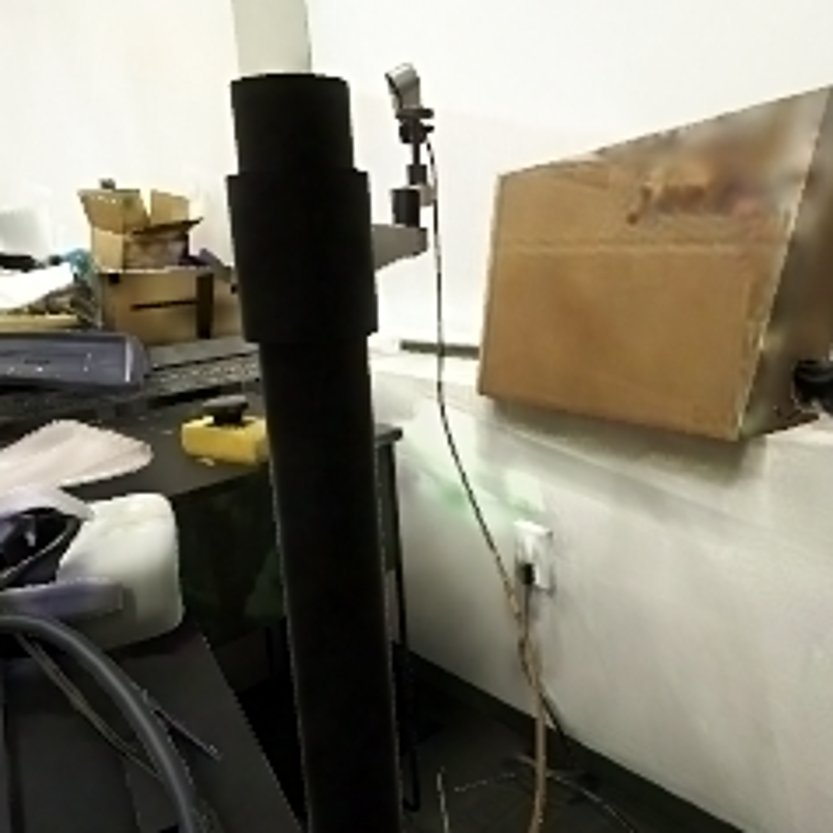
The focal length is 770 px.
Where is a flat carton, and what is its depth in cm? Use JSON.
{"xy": [747, 232], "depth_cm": 107.3}
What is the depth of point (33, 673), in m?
0.568
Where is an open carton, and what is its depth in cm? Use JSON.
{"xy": [110, 232], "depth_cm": 170.4}
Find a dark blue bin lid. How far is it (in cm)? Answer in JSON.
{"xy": [61, 358], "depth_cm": 141.9}
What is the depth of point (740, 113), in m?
1.089
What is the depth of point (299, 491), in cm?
21.7
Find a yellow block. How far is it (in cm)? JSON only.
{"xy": [222, 425], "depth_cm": 109.5}
